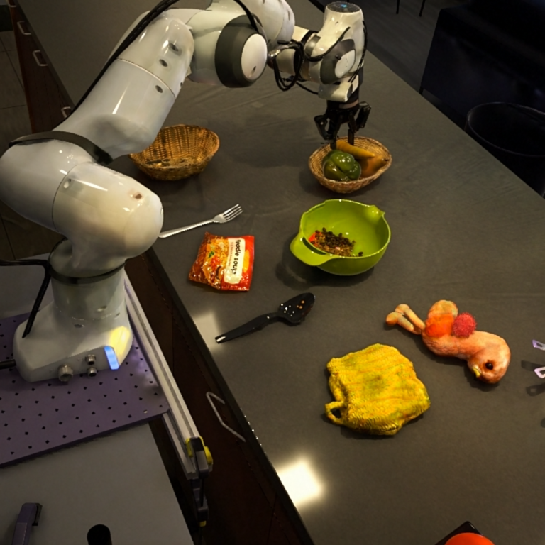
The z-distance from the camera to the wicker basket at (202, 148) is 166 centimeters.
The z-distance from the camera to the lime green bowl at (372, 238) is 146 centimeters.
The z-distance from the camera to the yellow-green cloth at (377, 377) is 119 centimeters.
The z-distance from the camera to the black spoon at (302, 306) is 132 centimeters.
